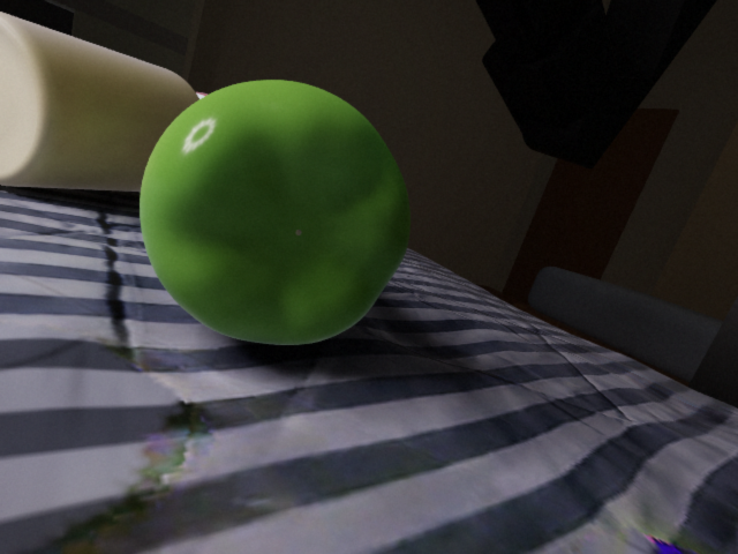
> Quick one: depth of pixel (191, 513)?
~5.2 centimetres
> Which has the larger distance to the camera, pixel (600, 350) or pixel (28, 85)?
pixel (600, 350)
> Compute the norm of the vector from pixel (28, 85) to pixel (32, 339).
~12.4 centimetres
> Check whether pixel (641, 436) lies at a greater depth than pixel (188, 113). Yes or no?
yes
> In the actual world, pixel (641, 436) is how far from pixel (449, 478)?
~8.7 centimetres
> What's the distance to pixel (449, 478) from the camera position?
~7.5 centimetres
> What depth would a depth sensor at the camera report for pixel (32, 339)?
~7.7 centimetres
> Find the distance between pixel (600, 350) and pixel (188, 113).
~26.1 centimetres
